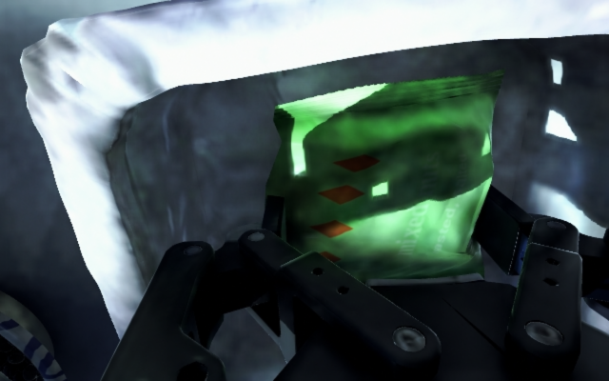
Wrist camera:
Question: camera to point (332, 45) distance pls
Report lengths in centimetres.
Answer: 8.4cm

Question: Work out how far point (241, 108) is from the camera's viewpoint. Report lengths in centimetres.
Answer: 15.6cm

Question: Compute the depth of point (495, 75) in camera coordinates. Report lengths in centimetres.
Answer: 13.2cm

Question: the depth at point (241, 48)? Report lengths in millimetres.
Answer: 82mm

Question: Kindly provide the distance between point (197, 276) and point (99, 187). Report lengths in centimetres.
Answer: 3.5cm

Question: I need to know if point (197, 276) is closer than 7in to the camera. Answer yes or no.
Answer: yes

